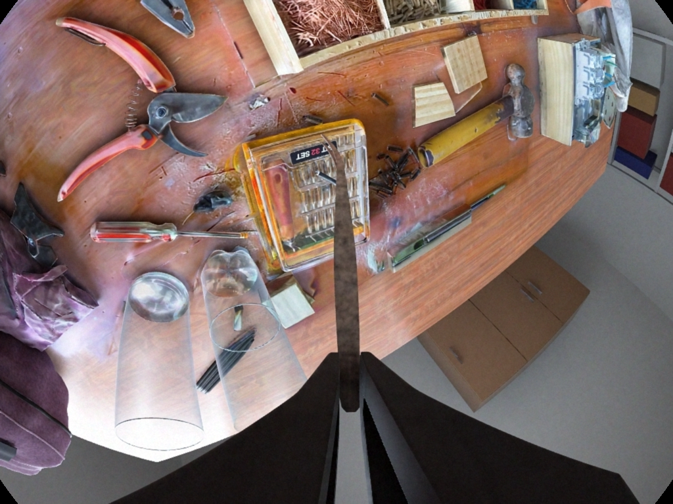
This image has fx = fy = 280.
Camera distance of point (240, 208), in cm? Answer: Around 23.7 centimeters
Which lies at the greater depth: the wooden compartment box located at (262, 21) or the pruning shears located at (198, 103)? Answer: The pruning shears
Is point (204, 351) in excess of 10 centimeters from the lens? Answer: Yes
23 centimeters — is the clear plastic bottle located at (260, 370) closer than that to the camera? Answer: Yes
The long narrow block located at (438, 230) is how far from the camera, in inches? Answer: Around 13.4 inches
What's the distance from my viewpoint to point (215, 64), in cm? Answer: Around 16.0 centimeters
